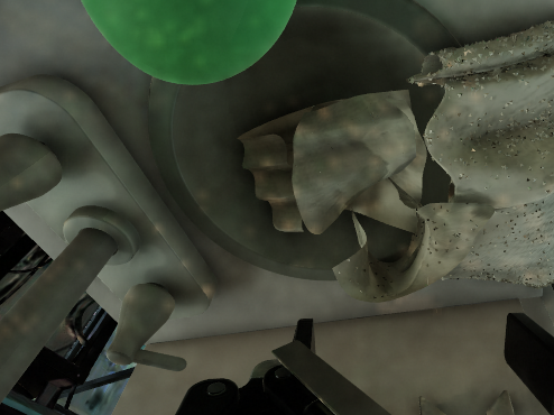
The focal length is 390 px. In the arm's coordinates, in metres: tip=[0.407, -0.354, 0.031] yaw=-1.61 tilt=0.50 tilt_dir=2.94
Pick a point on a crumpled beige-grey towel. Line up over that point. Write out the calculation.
Crumpled beige-grey towel: at (496, 143)
Where the gripper would land: (394, 196)
Error right in the image: about 0.035 m
Error up in the image: about 0.064 m
Image right, in the arm's axes = (cos(yaw), sin(yaw)) = (cos(-1.61), sin(-1.61)) = (-0.039, -0.999)
Image up, in the arm's axes = (-sin(yaw), cos(yaw)) = (0.999, -0.039)
Move = error right * image right + error up * image up = 0.035 * (-0.039, -0.999) + 0.064 * (0.999, -0.039) = (0.063, -0.037) m
Goal = tip + move = (0.407, -0.354) + (0.063, -0.037) = (0.470, -0.391) m
Distance to move = sqrt(0.063^2 + (-0.037)^2) = 0.073 m
Lined up before the move (within 0.02 m)? 0.073 >= 0.02, so no
